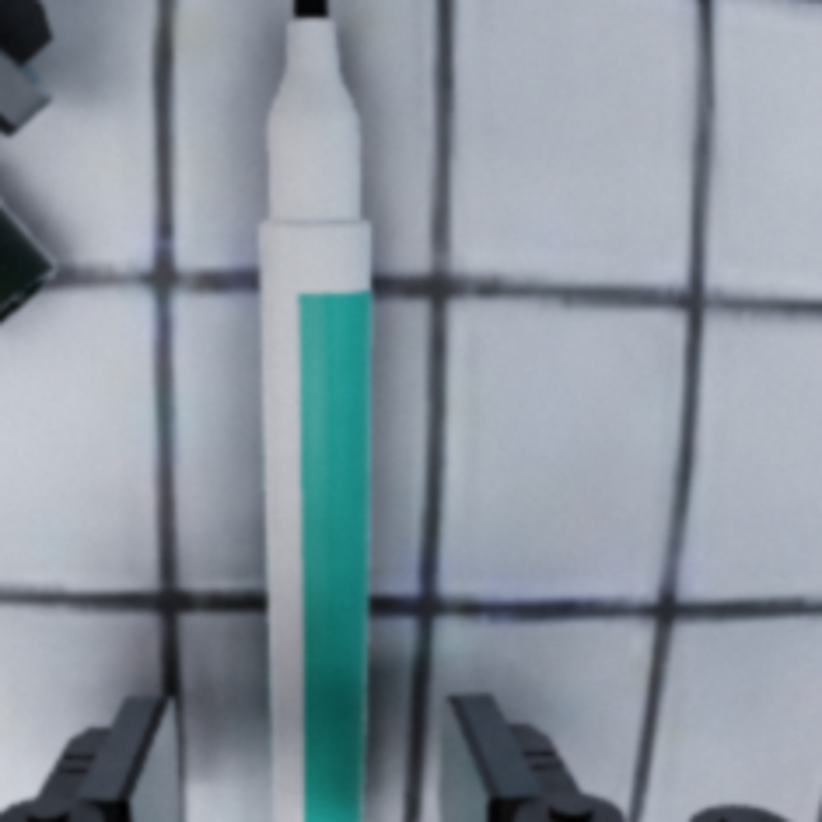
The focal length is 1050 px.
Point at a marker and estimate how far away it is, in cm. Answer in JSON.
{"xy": [334, 547], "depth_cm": 13.8}
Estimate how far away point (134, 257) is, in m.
0.142
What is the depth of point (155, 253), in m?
0.142
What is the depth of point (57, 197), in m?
0.140
